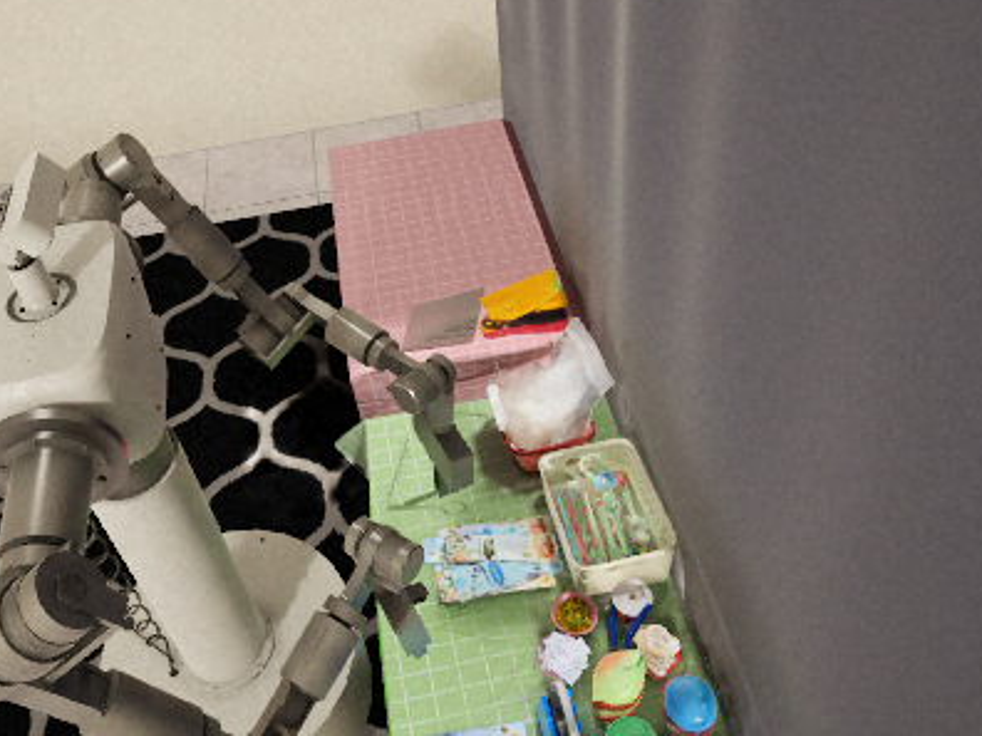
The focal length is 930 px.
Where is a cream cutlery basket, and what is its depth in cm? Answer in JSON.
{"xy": [608, 457], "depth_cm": 184.4}
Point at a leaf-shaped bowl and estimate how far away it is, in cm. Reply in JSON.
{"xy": [616, 685], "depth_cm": 149.6}
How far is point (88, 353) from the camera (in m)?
1.105
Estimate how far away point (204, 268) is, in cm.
160.1
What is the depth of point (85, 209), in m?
1.432
